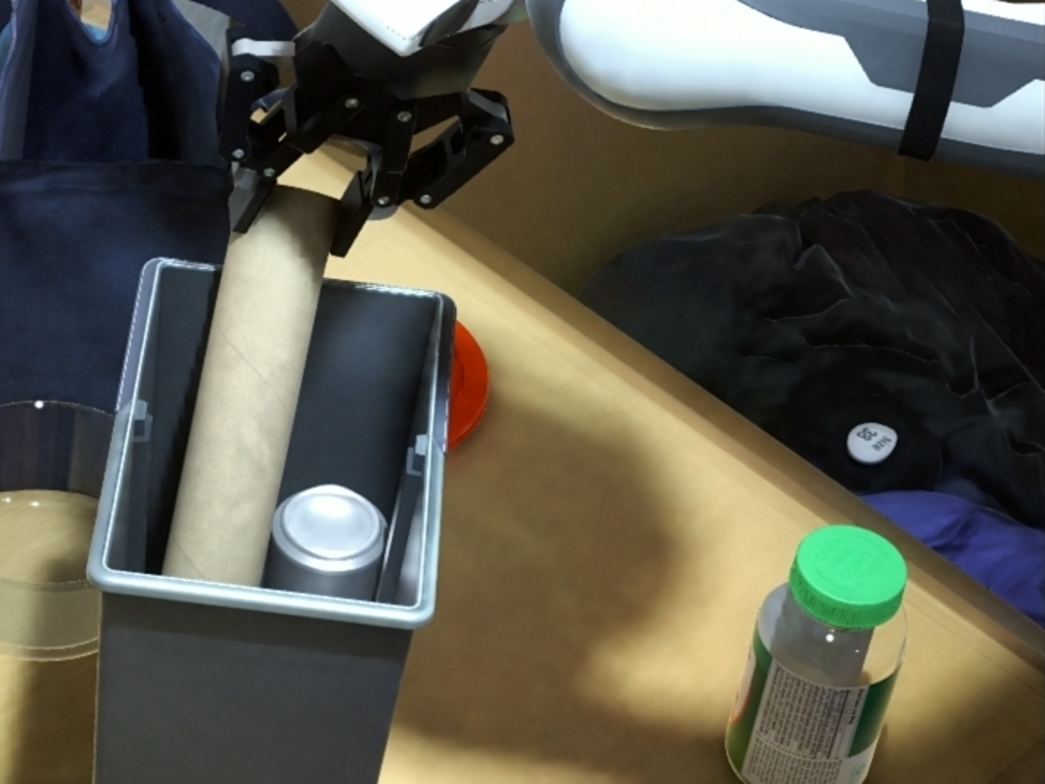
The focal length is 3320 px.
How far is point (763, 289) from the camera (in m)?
2.414
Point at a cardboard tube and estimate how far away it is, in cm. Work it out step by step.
Pixel: (245, 378)
Edge pixels: (201, 375), (298, 396)
Apparent span = √((298 - 201)² + (396 - 375)²) = 99 px
Actual span ≈ 4.6 cm
Depth = focal length · actual span / apparent span = 3320 · 4.6 / 99 = 154.3 cm
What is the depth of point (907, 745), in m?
1.873
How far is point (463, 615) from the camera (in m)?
1.916
